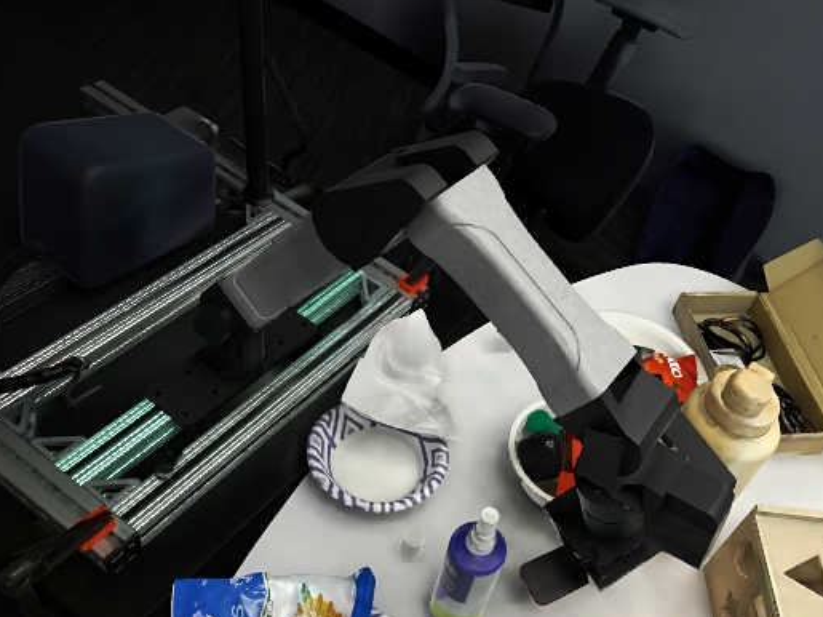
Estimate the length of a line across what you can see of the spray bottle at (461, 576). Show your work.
Actual size ≈ 5.0 cm
Endpoints: (441, 570), (493, 587)
Apparent size = sqrt((493 - 441)^2 + (587 - 570)^2) = 55 px
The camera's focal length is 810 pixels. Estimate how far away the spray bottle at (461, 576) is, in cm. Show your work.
Depth = focal length * actual size / apparent size = 810 * 5.0 / 55 = 73.6 cm
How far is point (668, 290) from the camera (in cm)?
121.4
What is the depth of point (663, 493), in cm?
60.4
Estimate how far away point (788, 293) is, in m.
1.163
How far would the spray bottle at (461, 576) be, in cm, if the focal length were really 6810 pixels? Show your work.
Depth = focal length * actual size / apparent size = 6810 * 5.0 / 55 = 619.1 cm
